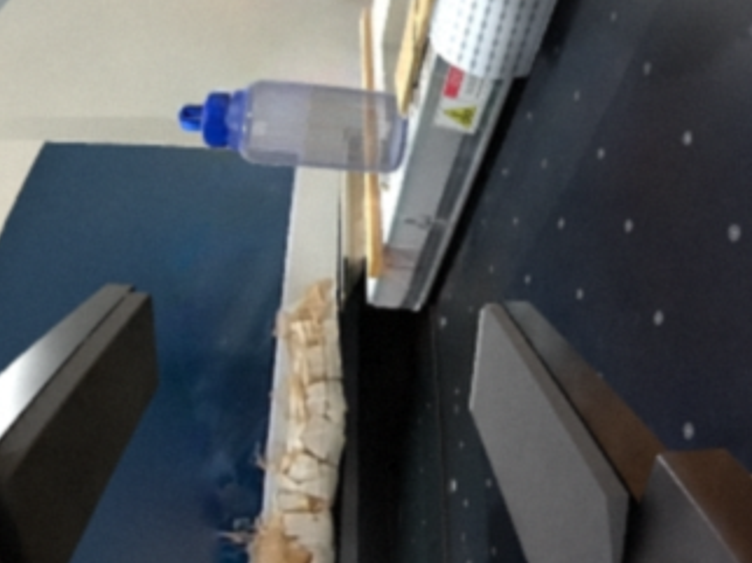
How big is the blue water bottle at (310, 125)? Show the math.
Real size: about 20.3 cm
Edges: (229, 118), (408, 134)
Size in pixels = sqrt((408 - 229)^2 + (134 - 118)^2) = 180 px
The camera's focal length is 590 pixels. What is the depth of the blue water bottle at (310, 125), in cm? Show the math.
Distance = focal length * real size / size in pixels = 590 * 20.3 / 180 = 66.5 cm
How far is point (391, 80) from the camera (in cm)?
91.8
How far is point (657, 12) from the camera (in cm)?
32.5
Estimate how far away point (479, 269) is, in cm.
70.2
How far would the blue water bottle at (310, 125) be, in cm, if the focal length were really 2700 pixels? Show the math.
Distance = focal length * real size / size in pixels = 2700 * 20.3 / 180 = 304.5 cm
